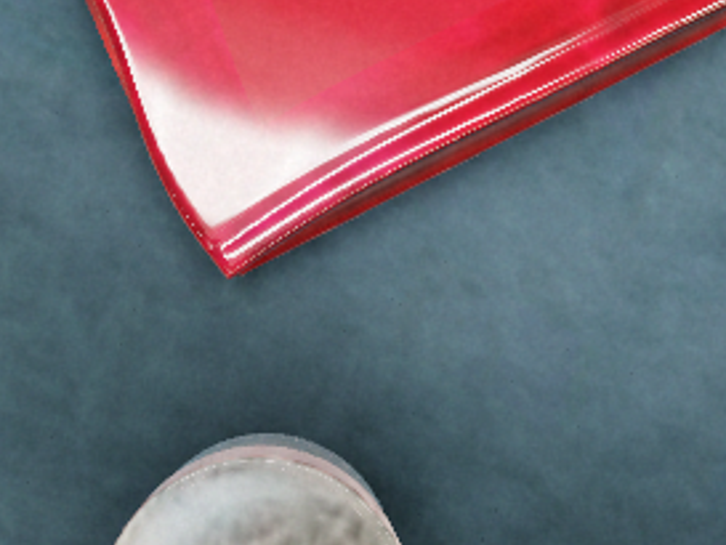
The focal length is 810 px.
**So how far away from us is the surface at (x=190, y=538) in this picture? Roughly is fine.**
Around 0.15 m

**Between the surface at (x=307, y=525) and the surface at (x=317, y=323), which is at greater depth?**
The surface at (x=317, y=323)

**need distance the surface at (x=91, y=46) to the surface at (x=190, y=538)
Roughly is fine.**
Around 0.12 m

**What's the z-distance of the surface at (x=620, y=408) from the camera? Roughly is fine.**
Around 0.20 m

